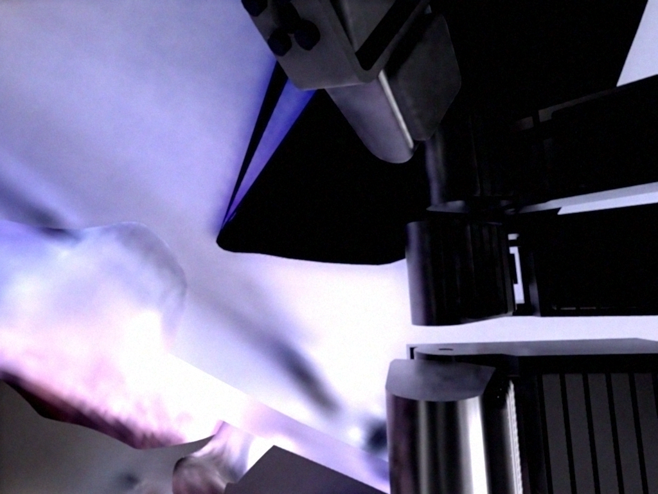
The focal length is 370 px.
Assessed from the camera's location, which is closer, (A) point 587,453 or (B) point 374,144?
(A) point 587,453

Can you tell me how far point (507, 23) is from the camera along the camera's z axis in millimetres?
117

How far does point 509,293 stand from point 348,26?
6.5cm

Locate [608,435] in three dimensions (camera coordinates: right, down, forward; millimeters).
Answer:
(46, 31, 61)

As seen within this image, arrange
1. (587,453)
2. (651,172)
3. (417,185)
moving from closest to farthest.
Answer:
1. (587,453)
2. (651,172)
3. (417,185)

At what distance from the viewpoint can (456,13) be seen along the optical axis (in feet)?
0.371

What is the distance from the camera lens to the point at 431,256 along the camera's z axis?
7.9cm

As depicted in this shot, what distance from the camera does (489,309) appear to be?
0.261 ft

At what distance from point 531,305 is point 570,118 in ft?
0.156

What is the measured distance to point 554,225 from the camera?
0.288 feet

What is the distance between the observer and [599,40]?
12.5 centimetres

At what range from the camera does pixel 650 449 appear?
60mm

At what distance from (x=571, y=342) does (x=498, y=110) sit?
7.5 centimetres

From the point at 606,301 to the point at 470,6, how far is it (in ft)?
0.307

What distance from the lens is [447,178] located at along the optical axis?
0.091 metres

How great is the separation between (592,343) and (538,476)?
31 mm

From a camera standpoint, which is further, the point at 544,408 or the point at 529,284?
the point at 529,284

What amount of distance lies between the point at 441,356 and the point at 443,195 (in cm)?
4.0

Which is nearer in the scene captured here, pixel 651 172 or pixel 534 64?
pixel 651 172

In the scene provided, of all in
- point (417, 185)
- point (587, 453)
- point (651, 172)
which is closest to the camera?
point (587, 453)

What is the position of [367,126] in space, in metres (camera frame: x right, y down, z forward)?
(0.009, -0.026, 0.081)

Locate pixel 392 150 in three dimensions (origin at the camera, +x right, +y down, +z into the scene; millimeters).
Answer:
(14, -22, 84)

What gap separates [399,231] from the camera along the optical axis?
113mm
